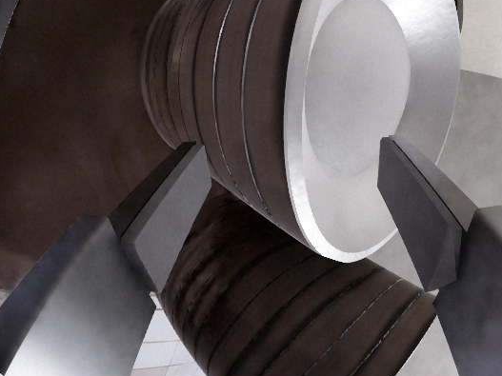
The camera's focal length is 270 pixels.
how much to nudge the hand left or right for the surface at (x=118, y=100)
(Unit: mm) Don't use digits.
left: one hundred eighty-eight millimetres
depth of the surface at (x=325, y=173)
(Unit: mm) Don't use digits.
one hundred seventy-four millimetres
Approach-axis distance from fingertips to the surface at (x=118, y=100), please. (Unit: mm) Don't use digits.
one hundred seventy-three millimetres
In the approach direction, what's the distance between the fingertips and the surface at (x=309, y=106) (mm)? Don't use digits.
seventy-eight millimetres
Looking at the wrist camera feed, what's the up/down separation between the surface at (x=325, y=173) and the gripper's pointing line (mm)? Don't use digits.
down: forty-nine millimetres
